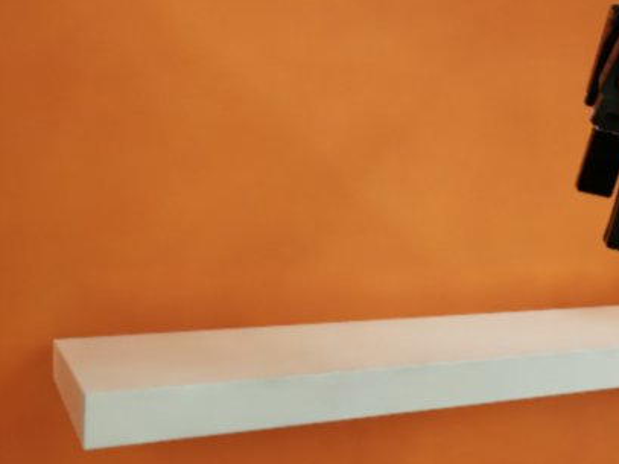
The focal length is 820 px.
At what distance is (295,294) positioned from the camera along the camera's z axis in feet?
2.060

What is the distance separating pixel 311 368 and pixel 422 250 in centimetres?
24.8

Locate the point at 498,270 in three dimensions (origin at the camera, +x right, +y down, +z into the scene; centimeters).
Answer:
(16.2, 3.3, 69.1)

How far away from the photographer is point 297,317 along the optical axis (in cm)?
63.0

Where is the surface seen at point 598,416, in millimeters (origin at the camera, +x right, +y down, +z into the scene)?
(266, 169, 740)

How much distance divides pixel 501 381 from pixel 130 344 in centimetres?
23.6

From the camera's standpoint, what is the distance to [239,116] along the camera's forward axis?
60.3cm

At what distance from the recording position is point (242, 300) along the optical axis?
614 mm

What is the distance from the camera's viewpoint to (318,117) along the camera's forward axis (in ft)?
2.048

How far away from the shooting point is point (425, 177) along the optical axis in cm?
66.0

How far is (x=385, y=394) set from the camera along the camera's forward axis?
0.441 meters

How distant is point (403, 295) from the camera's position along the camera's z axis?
66.0 centimetres

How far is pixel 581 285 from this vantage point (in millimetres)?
723

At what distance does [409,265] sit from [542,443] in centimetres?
21.1

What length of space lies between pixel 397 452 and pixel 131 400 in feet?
1.083

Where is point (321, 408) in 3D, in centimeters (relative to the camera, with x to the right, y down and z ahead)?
(0.7, 9.1, 42.8)
